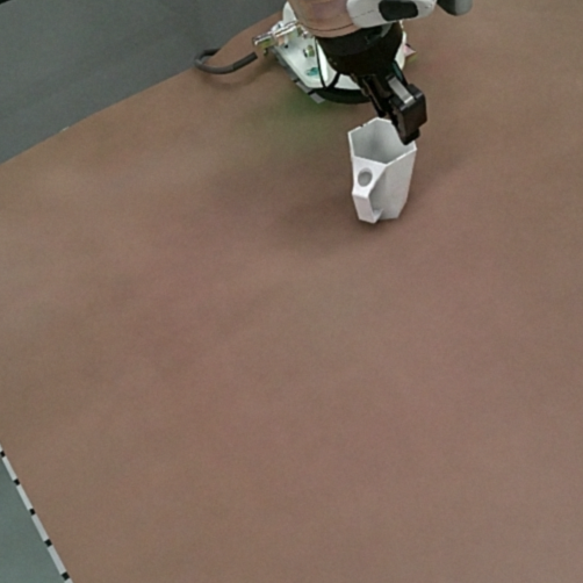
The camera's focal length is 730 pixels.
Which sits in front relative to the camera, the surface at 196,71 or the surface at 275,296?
The surface at 275,296

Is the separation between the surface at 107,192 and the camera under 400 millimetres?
No

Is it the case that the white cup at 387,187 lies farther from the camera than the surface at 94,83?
No

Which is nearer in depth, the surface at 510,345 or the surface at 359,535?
The surface at 359,535

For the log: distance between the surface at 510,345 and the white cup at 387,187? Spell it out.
Two hundred thirty-eight millimetres

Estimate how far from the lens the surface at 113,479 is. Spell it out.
Seven hundred forty-five millimetres

